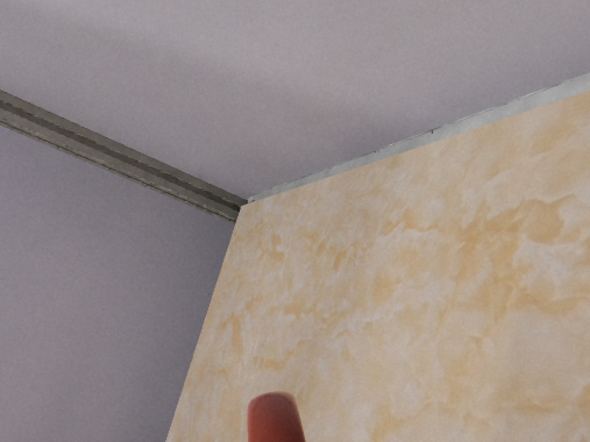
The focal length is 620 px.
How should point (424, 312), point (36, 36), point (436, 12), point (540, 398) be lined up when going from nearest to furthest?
point (540, 398) < point (436, 12) < point (424, 312) < point (36, 36)

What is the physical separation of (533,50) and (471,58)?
3.9 centimetres

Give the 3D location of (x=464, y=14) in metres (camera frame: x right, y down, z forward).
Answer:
(0.100, -0.122, 0.368)

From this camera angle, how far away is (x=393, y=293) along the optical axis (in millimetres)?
442

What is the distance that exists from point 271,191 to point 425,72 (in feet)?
1.123

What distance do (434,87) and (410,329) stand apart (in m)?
0.175

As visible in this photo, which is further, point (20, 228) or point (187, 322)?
point (187, 322)

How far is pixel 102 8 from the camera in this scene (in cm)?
47.1

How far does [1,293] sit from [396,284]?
1.542ft

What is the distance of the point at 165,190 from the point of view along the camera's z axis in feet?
2.531

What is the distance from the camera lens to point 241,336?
62.8 cm

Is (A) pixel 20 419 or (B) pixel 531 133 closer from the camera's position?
(B) pixel 531 133

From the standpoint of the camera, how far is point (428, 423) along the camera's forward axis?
364 millimetres

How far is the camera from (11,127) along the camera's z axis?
2.308 feet

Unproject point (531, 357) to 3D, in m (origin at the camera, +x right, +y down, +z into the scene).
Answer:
(0.124, 0.072, 0.322)

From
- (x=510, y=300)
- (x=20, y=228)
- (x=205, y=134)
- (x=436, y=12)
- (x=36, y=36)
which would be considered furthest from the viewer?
(x=20, y=228)

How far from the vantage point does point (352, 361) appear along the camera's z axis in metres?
0.453

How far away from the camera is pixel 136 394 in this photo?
74.6 cm

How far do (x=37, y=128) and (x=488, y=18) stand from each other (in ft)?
1.721

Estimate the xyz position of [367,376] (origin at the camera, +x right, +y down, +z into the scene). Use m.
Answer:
(0.051, 0.109, 0.431)

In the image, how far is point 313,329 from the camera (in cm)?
51.5

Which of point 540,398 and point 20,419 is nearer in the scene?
point 540,398

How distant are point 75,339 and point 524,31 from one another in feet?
1.915
